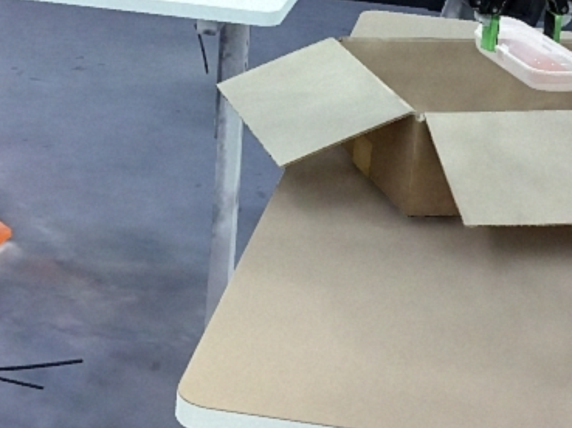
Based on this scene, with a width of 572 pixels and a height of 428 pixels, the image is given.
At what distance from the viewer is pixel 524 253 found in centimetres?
140.7

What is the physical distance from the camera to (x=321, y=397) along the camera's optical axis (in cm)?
112.3

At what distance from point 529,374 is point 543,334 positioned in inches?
2.96

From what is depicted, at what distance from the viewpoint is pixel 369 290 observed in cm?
130.4

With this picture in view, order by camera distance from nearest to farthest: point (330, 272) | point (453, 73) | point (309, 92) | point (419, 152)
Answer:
point (330, 272)
point (419, 152)
point (309, 92)
point (453, 73)

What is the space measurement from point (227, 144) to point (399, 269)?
1198mm

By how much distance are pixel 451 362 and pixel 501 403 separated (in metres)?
0.07

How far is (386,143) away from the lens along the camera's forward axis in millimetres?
1504

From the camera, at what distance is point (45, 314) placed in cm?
334.9

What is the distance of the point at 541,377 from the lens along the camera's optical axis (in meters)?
1.18

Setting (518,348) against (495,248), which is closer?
(518,348)

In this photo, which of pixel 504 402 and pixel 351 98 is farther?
pixel 351 98

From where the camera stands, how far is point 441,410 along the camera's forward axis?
1.12m

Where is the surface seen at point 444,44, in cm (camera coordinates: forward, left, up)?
(169.2, -16.4, 17.6)

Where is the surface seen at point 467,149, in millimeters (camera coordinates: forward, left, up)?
(1412, -156, 55)

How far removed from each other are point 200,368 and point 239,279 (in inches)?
6.48

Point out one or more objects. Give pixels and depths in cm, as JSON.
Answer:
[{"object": "pink glasses case", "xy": [523, 58], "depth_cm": 154.0}]

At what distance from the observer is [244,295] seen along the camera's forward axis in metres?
1.28
